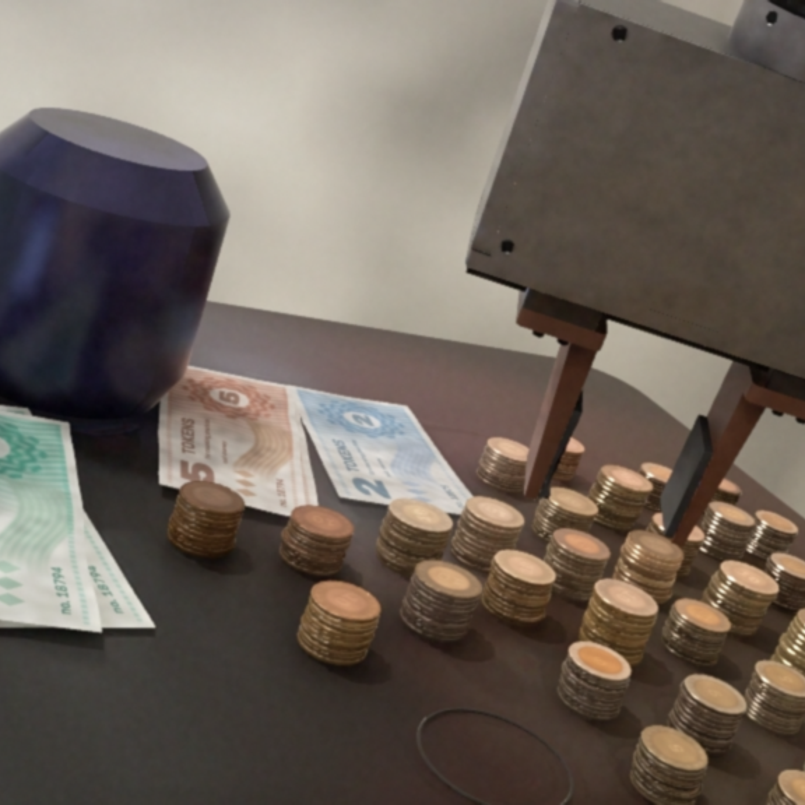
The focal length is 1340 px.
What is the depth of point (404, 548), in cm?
57.2
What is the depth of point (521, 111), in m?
0.372
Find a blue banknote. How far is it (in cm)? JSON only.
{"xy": [408, 457], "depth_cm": 69.7}
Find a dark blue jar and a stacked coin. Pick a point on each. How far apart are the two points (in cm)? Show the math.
Dark blue jar: pixel (88, 324), depth ~ 58.3 cm
Stacked coin: pixel (336, 523), depth ~ 55.5 cm
Difference in the image plane ~ 13.9 cm
Depth difference = 58.3 - 55.5 = 2.8 cm
Total distance = sqrt(difference in the image plane**2 + depth difference**2) = sqrt(13.9**2 + 2.8**2) = 14.2 cm
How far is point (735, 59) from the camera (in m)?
0.363
